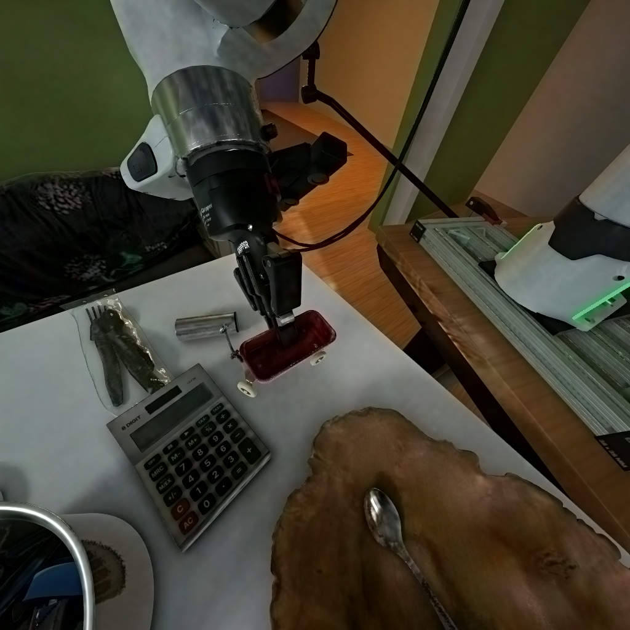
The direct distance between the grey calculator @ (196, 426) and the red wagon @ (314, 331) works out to 17 centimeters.
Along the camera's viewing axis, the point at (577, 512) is 26 centimeters out.
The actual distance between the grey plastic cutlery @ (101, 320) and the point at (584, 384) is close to 67 centimeters.
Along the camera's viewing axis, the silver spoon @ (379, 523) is 22 centimeters out.
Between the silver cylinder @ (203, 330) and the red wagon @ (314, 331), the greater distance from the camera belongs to the silver cylinder.
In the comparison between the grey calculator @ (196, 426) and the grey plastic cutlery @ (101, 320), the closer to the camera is the grey calculator.
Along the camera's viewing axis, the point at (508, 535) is 21 centimeters out.
